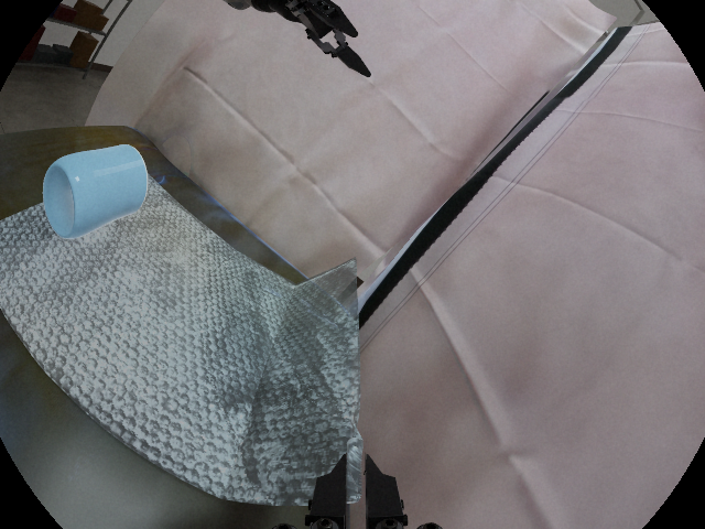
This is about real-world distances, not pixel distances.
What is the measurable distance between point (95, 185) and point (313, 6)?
0.259 m

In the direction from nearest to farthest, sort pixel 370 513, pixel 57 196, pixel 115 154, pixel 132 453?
1. pixel 370 513
2. pixel 132 453
3. pixel 57 196
4. pixel 115 154

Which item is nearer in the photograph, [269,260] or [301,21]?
[301,21]

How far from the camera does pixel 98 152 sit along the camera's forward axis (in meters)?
0.155

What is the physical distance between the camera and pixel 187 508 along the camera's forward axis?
103 millimetres

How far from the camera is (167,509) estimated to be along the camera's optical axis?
0.303 feet

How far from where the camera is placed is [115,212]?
0.184 meters

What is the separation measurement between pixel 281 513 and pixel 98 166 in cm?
32.7

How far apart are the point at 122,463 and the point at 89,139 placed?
0.441m

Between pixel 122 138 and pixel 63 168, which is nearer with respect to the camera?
pixel 63 168

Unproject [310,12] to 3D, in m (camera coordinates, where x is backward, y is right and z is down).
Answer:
(-0.206, -0.047, -0.280)

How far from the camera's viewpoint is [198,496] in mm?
116

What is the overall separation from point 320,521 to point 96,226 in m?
0.274

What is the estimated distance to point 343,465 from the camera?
105mm

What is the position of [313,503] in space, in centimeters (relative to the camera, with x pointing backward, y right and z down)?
(-7.2, -1.4, 8.8)

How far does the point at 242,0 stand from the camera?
0.228 m

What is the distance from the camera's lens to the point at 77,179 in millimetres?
128
